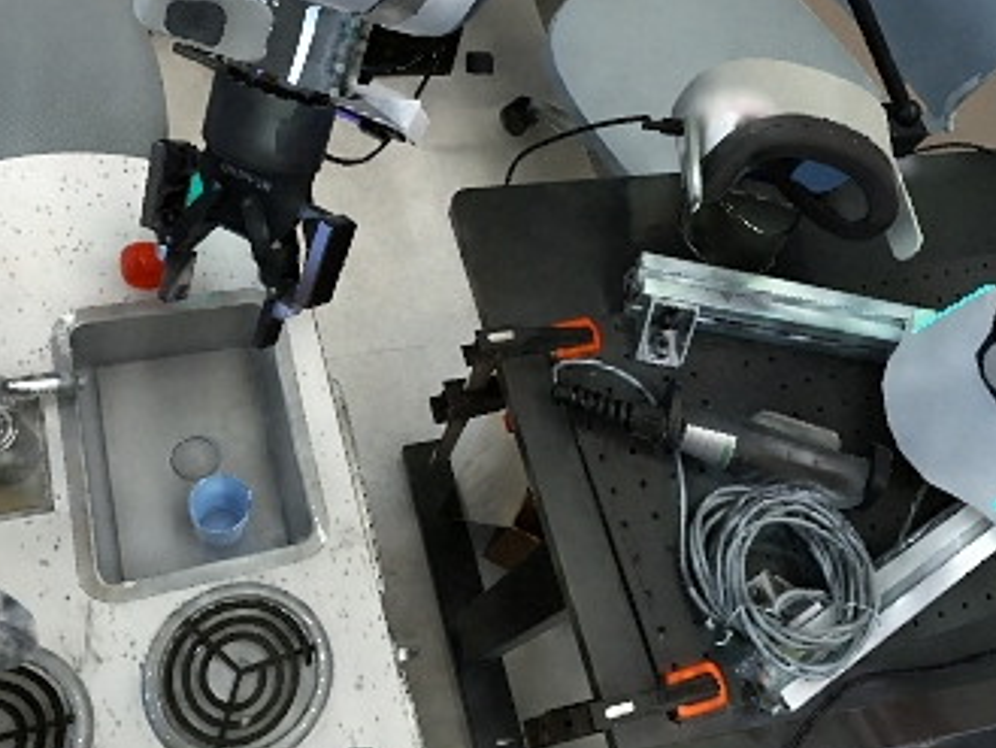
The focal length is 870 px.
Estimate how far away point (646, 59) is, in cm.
120.5
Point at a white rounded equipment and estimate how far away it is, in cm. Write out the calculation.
Location: (764, 137)
Endpoints: (663, 118), (898, 173)
Span in pixels = sqrt((898 - 663)^2 + (173 - 118)^2) = 241 px
Real span: about 18.4 cm
Depth = focal length * real span / span in pixels = 870 * 18.4 / 241 = 66.4 cm
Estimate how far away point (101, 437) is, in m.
0.753
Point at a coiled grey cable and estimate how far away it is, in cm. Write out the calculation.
Location: (864, 585)
Endpoints: (708, 494), (862, 647)
Span in pixels = sqrt((862 - 708)^2 + (647 - 494)^2) = 217 px
Real span: about 14.2 cm
Depth = focal length * real span / span in pixels = 870 * 14.2 / 217 = 56.9 cm
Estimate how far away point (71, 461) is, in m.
0.681
